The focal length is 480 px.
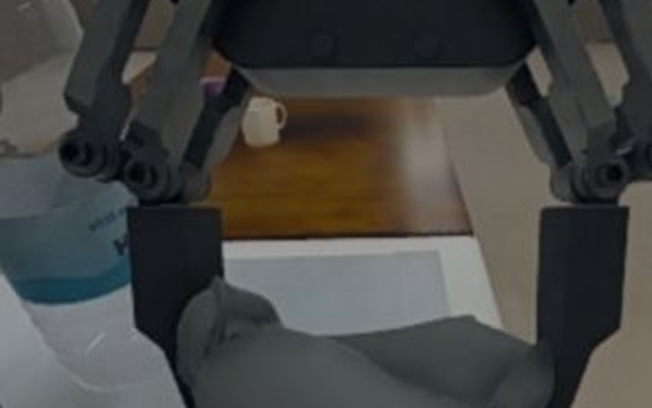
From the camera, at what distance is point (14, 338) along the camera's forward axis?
30.1cm

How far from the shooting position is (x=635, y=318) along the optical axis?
1.556 m

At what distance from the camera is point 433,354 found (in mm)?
130

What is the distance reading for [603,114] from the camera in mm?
86

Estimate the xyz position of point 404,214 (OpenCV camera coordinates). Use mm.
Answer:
(163, 30, 953)

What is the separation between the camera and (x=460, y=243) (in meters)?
0.799

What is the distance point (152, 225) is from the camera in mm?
108

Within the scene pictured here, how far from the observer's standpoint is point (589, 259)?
0.093 metres

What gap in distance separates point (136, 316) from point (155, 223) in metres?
0.021

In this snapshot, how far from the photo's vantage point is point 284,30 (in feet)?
0.335

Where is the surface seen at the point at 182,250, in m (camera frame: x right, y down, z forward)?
(-0.029, 0.011, 0.107)

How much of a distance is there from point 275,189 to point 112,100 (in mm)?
982

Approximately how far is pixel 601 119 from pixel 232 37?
7.1 centimetres

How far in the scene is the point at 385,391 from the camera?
8.7 centimetres

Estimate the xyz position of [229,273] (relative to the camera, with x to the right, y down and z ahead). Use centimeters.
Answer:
(-6.1, 5.1, 33.8)

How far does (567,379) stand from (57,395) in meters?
0.258

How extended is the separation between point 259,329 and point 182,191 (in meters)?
0.034
